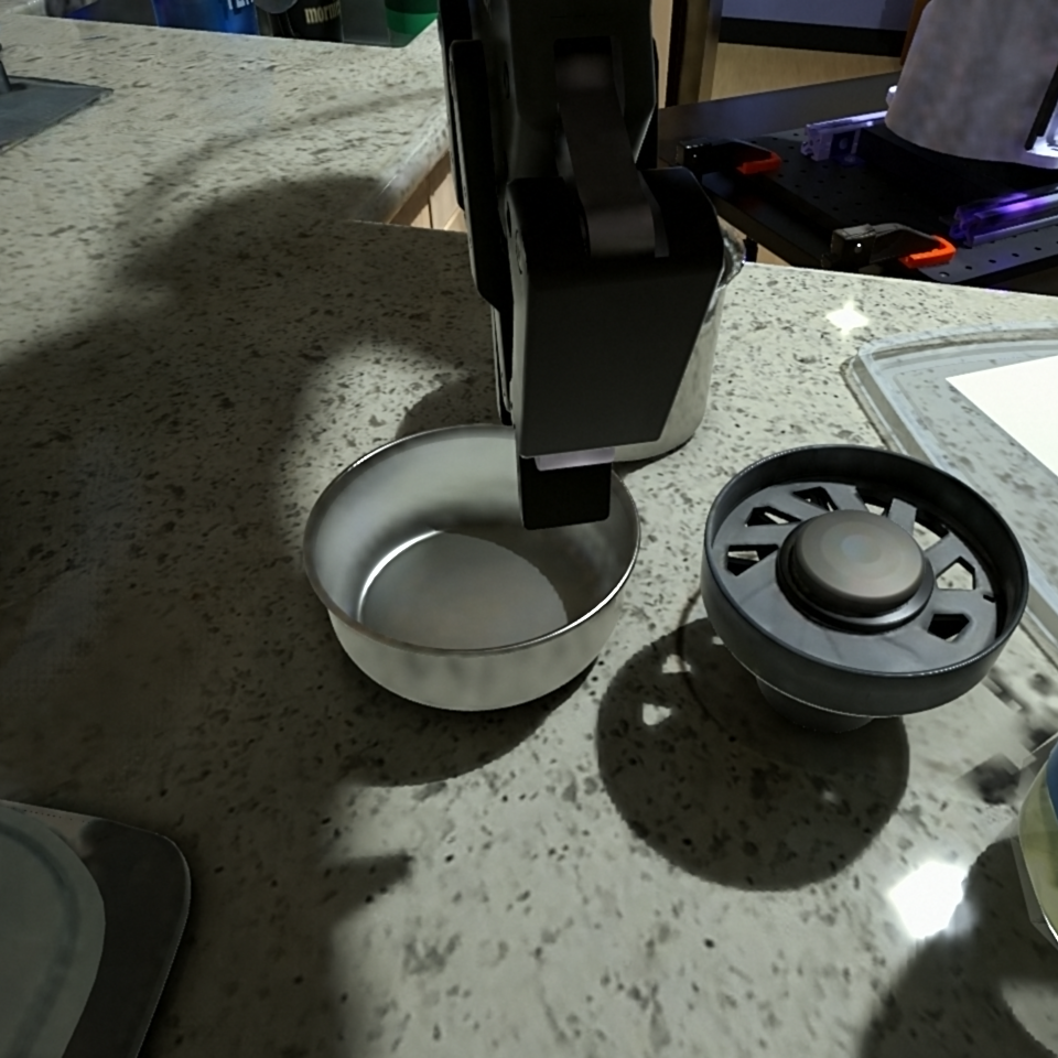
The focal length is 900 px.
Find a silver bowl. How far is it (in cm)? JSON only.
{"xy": [421, 539], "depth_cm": 35.3}
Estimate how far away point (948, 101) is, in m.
0.72
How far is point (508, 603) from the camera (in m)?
0.33
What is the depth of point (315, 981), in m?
0.23
